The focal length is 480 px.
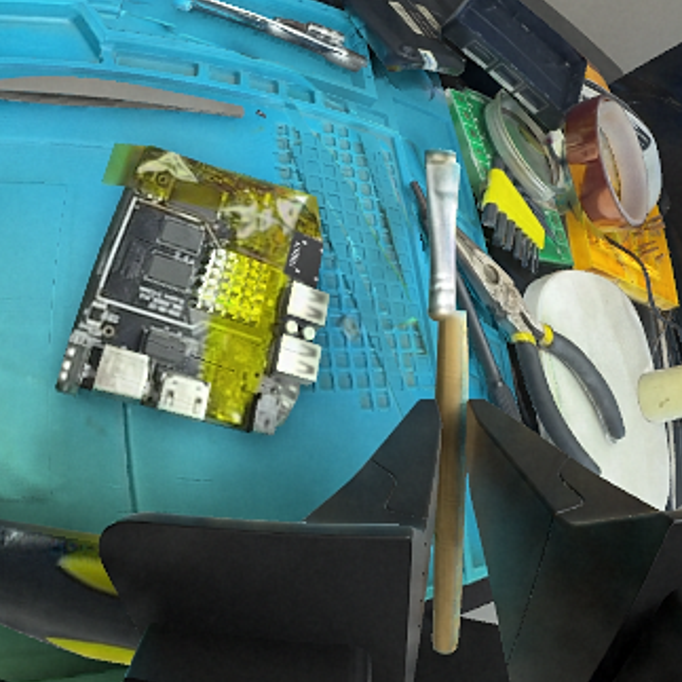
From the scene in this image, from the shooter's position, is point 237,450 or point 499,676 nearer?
point 237,450

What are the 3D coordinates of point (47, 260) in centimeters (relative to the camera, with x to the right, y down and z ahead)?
(-9.3, -2.7, 13.3)

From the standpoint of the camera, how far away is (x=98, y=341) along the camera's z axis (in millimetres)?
131

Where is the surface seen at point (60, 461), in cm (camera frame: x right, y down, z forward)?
(-8.2, 3.3, 12.0)

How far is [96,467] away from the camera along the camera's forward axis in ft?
0.412

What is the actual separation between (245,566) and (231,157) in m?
0.173

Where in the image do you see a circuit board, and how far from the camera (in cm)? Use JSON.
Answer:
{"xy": [233, 267], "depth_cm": 15.7}

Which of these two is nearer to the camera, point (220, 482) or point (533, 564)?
point (533, 564)

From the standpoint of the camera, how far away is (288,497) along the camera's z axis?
0.153m

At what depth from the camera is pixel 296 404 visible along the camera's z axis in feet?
0.540

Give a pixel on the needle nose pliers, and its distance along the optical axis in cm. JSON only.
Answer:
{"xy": [520, 317], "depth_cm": 21.6}

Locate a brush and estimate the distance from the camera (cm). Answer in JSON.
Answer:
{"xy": [442, 634], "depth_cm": 10.2}

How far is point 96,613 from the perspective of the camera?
8.8cm

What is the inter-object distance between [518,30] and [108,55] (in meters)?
0.263

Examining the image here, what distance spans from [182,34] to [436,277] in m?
0.176

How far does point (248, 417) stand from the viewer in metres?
0.149

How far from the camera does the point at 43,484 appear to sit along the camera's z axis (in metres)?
0.115

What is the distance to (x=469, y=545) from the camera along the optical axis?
7.34 inches

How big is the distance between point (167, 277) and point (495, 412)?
108mm

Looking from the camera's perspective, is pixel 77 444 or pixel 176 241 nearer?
pixel 77 444
